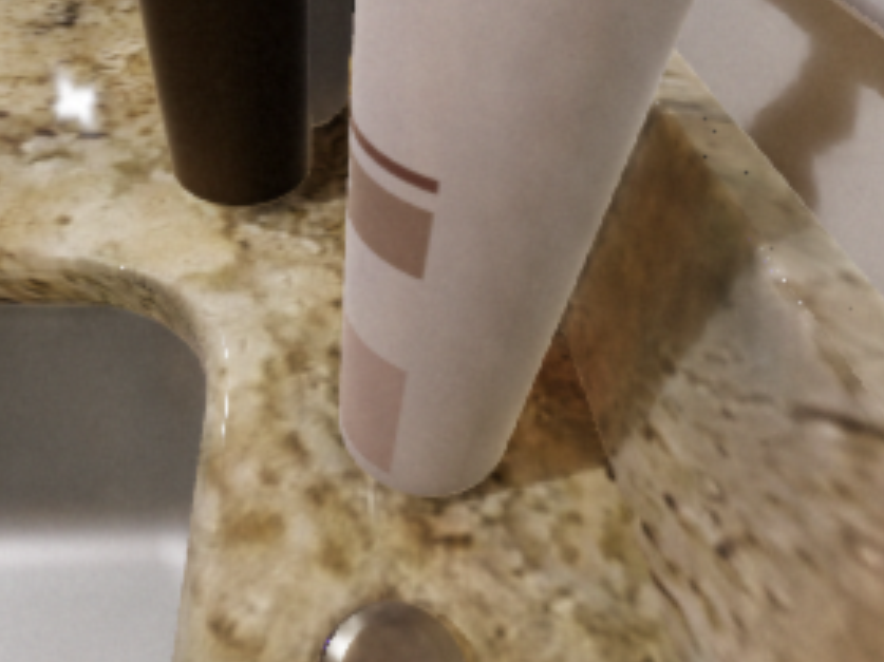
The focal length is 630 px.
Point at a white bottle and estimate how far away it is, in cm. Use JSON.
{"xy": [489, 194], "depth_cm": 11.6}
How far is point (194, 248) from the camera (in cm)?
29.0
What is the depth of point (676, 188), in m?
0.181
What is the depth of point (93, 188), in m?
0.316
